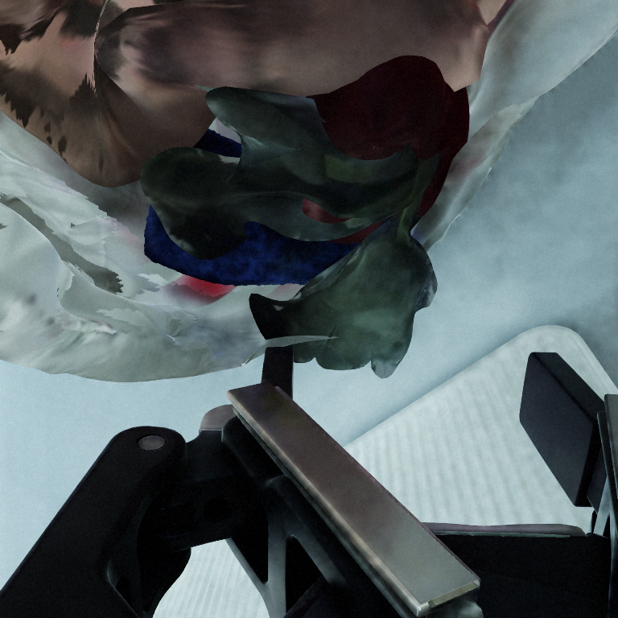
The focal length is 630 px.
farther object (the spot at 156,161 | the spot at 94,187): spot at 94,187
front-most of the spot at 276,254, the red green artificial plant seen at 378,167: red green artificial plant seen at 378,167
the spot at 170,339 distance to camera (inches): 9
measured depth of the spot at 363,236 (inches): 9
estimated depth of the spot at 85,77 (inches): 8
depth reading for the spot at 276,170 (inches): 8
